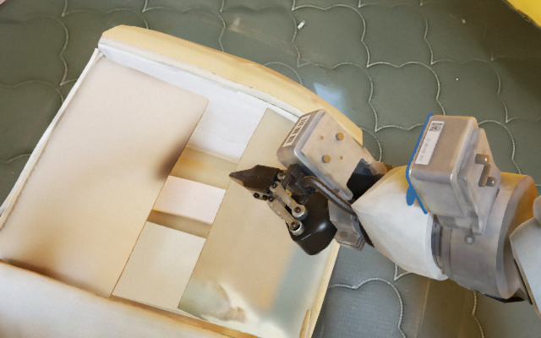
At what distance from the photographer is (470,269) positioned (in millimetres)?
289

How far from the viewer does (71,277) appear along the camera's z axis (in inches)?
18.08

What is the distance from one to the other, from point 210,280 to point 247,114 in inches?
7.95

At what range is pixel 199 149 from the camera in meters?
0.722

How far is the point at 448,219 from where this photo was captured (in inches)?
11.12

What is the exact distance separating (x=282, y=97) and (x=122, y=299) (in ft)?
1.070

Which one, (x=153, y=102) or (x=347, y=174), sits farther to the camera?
(x=153, y=102)

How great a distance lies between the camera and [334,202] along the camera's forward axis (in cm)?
31.6

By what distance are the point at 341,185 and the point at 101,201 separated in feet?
0.864

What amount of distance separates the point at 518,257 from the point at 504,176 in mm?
52

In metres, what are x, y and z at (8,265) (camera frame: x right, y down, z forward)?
(-0.223, 0.082, 0.428)

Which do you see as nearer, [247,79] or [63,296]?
[63,296]

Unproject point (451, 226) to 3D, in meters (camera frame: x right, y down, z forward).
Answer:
(0.103, 0.033, 0.287)

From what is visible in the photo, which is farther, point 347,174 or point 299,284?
point 299,284

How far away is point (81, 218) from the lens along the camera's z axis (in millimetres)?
480

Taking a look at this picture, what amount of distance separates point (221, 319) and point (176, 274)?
172 mm

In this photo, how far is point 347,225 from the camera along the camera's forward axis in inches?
13.65

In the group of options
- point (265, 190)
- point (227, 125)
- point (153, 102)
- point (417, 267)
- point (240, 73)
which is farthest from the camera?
point (227, 125)

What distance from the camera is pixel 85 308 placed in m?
0.434

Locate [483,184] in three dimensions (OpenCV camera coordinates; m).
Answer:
(0.110, 0.008, 0.259)

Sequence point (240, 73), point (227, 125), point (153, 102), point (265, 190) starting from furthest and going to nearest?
point (227, 125)
point (240, 73)
point (153, 102)
point (265, 190)

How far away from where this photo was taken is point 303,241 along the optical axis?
0.368 m

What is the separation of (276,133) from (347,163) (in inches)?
8.78
